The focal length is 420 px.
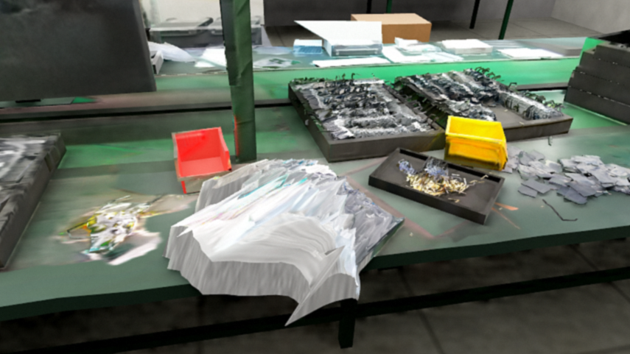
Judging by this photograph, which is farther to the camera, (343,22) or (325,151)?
(343,22)

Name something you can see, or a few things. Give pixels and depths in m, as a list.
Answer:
- dark green post [235, 38]: 0.796 m
- small black tray [470, 205]: 0.805 m
- large dark grey tray [371, 149]: 0.961 m

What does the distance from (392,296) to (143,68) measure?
1160 millimetres

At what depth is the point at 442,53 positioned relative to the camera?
1.76 meters

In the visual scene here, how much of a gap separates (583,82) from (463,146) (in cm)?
61.3

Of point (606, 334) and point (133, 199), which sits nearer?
point (133, 199)

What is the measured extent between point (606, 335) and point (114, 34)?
1823 mm

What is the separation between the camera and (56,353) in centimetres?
114.9

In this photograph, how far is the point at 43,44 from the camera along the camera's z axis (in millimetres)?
1044

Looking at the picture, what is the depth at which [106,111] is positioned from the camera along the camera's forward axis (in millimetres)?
1185

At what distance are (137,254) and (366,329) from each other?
985 mm

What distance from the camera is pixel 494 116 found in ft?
3.57

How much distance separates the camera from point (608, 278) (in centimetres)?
146.6

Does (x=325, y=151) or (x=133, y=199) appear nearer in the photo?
(x=133, y=199)

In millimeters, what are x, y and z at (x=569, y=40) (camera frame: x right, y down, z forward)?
(1200, -645, 2010)

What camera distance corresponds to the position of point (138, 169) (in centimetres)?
91.7

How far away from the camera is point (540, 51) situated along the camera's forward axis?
6.002ft

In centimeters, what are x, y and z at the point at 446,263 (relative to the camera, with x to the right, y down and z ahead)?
(54.9, 36.2, 174.2)
